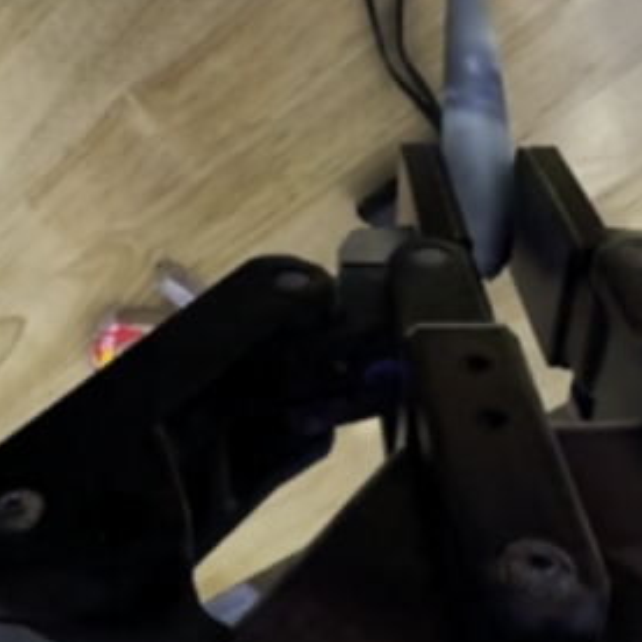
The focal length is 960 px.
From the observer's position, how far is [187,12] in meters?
0.448

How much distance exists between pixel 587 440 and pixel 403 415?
2.1 centimetres

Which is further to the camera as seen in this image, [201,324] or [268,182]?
[268,182]

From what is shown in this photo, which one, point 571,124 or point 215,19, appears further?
point 571,124

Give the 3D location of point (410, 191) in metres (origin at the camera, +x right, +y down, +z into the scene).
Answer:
(0.014, -0.020, 0.149)

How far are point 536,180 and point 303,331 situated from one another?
5.7 centimetres

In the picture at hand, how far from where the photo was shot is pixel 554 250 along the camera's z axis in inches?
5.61

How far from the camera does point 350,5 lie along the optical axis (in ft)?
1.473

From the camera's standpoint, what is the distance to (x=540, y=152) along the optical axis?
0.533 ft

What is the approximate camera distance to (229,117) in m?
0.482

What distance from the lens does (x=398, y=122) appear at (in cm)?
48.7

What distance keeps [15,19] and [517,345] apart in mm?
409

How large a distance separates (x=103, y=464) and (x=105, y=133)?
1.371 feet

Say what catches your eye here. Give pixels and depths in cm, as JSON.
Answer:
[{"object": "metal utensil", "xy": [489, 170], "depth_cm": 16.5}, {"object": "tape measure", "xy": [431, 115], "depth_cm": 46.9}]

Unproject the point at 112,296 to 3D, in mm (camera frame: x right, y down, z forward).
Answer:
(-119, -14, 548)

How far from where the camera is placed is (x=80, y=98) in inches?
18.62

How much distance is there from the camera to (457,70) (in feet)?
0.565

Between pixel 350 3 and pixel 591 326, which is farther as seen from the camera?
pixel 350 3
